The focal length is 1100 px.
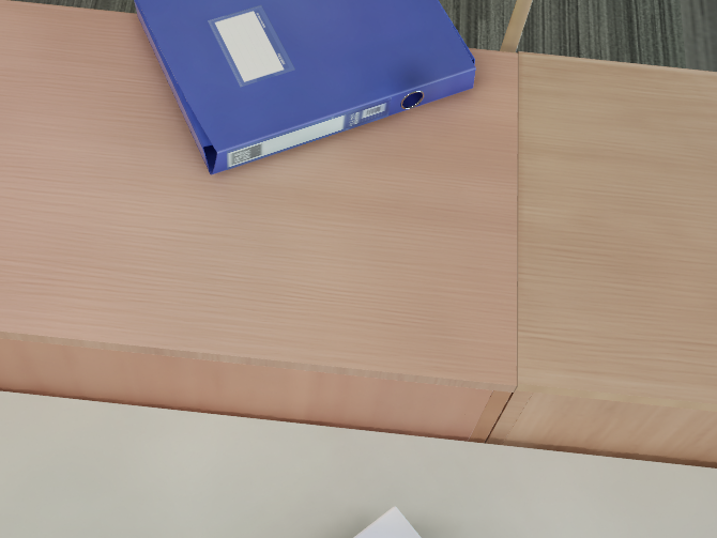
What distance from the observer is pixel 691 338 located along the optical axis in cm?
110.8

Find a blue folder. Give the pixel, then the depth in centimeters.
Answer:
(247,46), 118.7 centimeters

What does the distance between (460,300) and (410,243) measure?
0.080 meters

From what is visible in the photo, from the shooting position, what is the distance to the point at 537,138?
3.965 feet

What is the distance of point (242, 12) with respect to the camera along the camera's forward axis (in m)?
1.209

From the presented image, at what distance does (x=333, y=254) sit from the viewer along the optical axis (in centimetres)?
112.0

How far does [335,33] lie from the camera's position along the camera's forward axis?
1206 mm

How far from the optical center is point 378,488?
3.812 ft

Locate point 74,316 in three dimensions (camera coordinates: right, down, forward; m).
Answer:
(-0.278, 0.046, 1.063)

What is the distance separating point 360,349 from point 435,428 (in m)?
0.169

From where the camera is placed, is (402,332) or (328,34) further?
(328,34)

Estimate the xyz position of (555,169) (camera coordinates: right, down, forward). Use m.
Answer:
(0.213, -0.108, 1.191)

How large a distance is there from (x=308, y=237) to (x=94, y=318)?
23.0cm

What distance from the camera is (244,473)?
3.796 ft

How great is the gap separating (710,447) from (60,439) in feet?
2.258

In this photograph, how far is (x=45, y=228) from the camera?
1106 mm

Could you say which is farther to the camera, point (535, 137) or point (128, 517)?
point (535, 137)
